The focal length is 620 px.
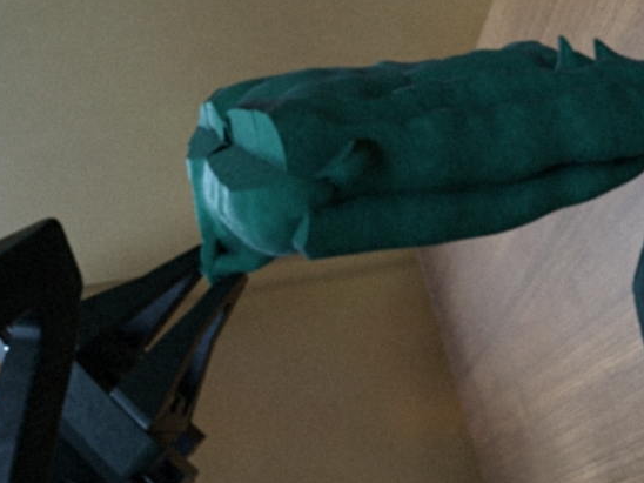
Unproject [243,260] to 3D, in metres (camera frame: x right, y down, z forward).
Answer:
(-0.033, 0.008, 0.260)

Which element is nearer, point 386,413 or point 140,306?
point 140,306

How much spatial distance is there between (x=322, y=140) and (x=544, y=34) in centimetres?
40.9

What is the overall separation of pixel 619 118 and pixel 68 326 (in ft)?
0.65

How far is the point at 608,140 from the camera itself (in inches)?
8.10

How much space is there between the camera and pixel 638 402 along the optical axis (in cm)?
44.0

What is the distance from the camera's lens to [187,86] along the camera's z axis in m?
0.62

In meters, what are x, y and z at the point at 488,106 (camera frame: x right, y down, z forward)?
(0.056, -0.046, 0.201)

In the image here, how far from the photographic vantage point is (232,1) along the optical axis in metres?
0.53

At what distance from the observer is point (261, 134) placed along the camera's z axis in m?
0.20

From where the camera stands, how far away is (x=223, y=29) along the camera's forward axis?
560mm

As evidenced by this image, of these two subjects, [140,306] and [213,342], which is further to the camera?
[213,342]

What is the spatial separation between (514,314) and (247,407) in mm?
443

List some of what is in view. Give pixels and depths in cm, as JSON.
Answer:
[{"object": "green cloth", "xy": [444, 153], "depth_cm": 18.3}]

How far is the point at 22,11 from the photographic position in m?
0.48

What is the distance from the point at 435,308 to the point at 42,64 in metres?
0.69

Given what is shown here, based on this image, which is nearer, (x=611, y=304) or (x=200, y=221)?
(x=200, y=221)

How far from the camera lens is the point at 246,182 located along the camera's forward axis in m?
0.19
